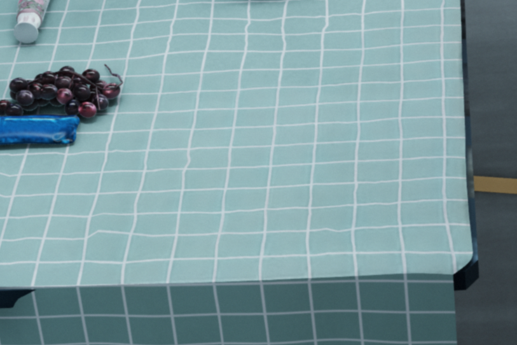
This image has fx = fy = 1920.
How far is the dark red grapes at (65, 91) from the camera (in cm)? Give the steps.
True span ≈ 13.5 cm
Opposite edges: (10, 95), (120, 89)
Apparent span = √((120 - 10)² + (95 - 89)²) = 110 px
Depth = focal length · true span / apparent span = 1920 · 13.5 / 110 = 235.6 cm
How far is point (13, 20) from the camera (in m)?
2.488
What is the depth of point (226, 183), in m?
2.131
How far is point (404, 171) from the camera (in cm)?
209.8
